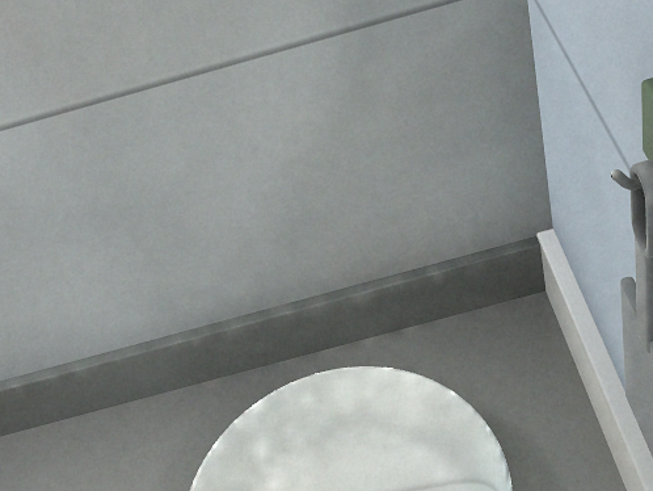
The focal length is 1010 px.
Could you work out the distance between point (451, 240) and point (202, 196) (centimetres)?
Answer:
17.2 cm
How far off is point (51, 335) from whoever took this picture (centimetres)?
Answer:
68.3 cm
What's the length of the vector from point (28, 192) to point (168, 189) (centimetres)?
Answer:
8.2 cm
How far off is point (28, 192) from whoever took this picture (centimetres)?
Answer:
59.6 cm
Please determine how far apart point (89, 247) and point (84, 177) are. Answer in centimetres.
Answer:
5.7 cm
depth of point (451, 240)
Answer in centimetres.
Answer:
67.4 cm
